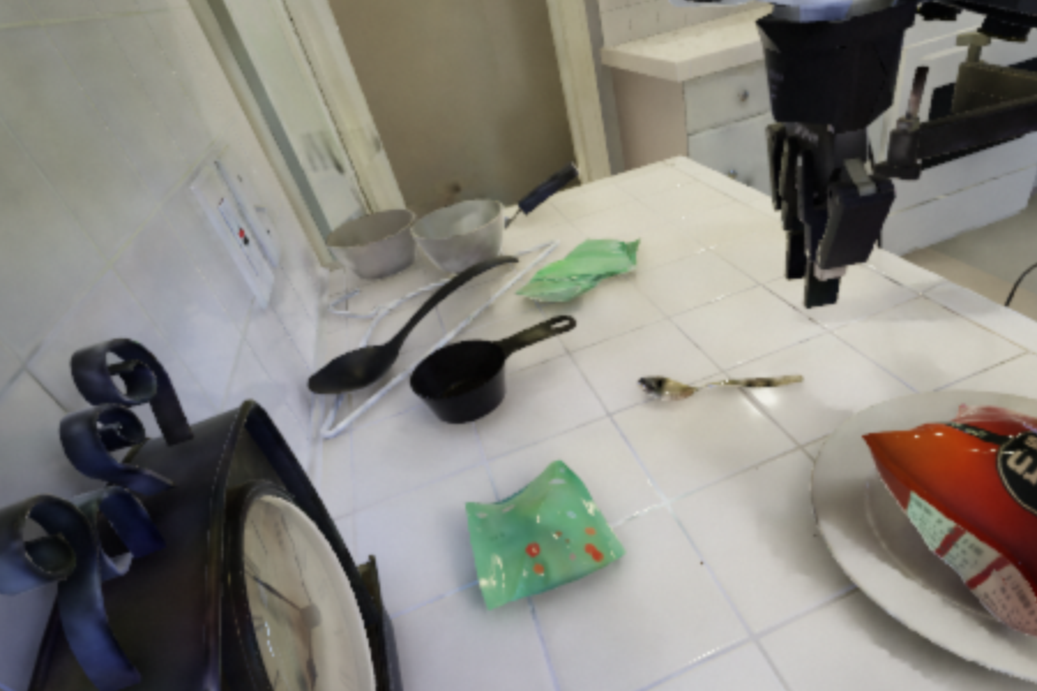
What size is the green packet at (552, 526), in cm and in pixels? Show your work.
Real size ≈ 8.9 cm
Edges: (474, 564), (596, 506)
Apparent size = √((596 − 474)² + (564 − 506)²) = 135 px
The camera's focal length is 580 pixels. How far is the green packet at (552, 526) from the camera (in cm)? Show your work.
Depth = focal length × real size ÷ apparent size = 580 × 8.9 ÷ 135 = 38.2 cm
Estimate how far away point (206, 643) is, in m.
0.167
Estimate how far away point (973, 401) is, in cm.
40.9
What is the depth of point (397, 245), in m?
0.795
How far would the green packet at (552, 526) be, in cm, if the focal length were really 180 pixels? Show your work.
Depth = focal length × real size ÷ apparent size = 180 × 8.9 ÷ 135 = 11.9 cm
